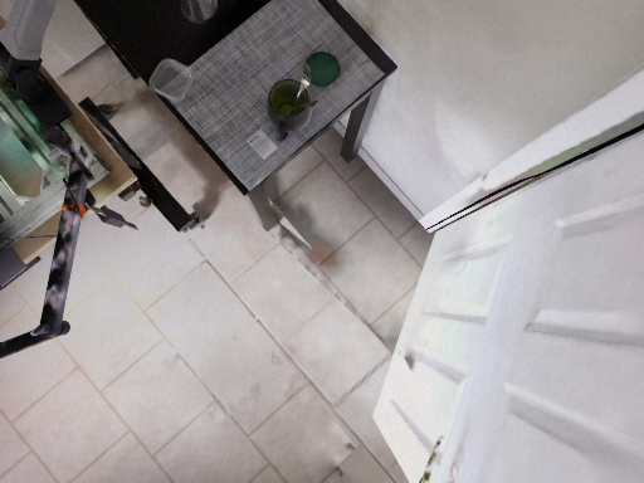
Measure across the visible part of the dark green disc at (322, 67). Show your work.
Physical size ≈ 9.0 cm
Edge pixels: (317, 51), (329, 85)
Size in pixels = √((329 - 317)² + (85 - 51)²) = 36 px
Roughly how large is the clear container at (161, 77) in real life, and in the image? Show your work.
Physical size ≈ 9.2 cm
Edge pixels: (162, 96), (180, 62)
Size in pixels = √((180 - 162)² + (96 - 62)²) = 38 px
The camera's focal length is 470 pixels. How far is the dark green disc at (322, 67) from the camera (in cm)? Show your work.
Distance from the camera = focal length · physical size / size in pixels = 470 · 9.0 / 36 = 117.5 cm
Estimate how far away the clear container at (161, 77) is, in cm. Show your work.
Distance from the camera = focal length · physical size / size in pixels = 470 · 9.2 / 38 = 113.8 cm
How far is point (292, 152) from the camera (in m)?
1.134
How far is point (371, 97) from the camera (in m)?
1.290
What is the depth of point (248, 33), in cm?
116.7
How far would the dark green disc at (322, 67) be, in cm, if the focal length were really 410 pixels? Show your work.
Distance from the camera = focal length · physical size / size in pixels = 410 · 9.0 / 36 = 102.5 cm
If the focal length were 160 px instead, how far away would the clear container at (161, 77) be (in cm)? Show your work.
Distance from the camera = focal length · physical size / size in pixels = 160 · 9.2 / 38 = 38.7 cm
